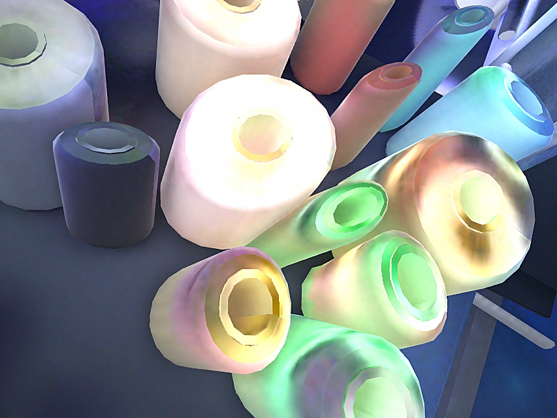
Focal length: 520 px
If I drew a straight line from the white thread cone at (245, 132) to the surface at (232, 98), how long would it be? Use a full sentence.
Taking depth into account, the white thread cone at (245, 132) and the surface at (232, 98) are 1.9 cm apart.
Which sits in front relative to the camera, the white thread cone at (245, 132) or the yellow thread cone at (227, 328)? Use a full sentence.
Of the yellow thread cone at (227, 328) and the white thread cone at (245, 132), the one nearer the lens is the yellow thread cone.
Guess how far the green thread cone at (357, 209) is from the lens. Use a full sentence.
The green thread cone at (357, 209) lies at roughly 22.2 cm from the camera.
